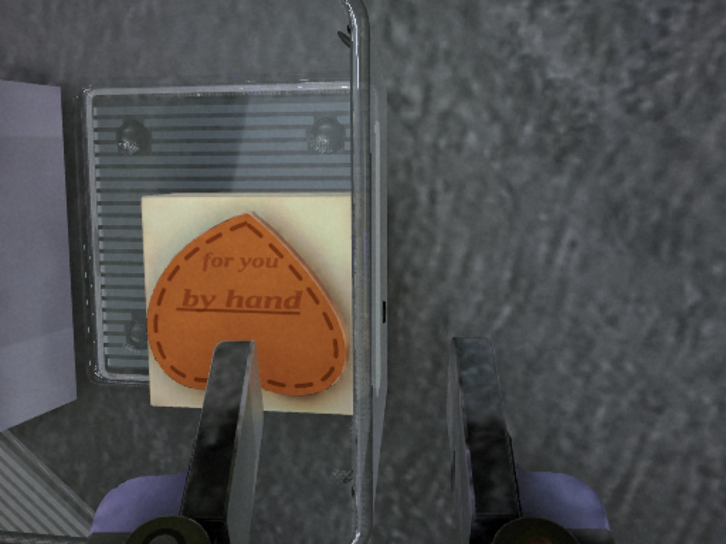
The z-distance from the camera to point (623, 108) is 19.9 cm.
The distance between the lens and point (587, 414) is 21.2 cm.
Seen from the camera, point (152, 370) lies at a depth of 20.5 cm.
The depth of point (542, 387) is 21.3 cm.
